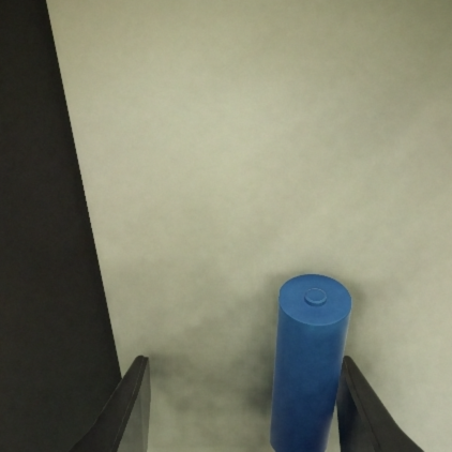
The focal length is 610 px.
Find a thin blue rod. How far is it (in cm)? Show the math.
Location: (319, 363)
Edge pixels: (274, 361), (341, 366)
Size in the image = sqrt((341 - 274)^2 + (366 - 361)^2) = 67 px
Real size: about 1.4 cm
Distance from the camera = focal length * real size / size in the image = 610 * 1.4 / 67 = 12.7 cm
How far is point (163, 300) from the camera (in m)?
0.135
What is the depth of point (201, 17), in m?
0.096
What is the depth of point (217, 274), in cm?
13.0
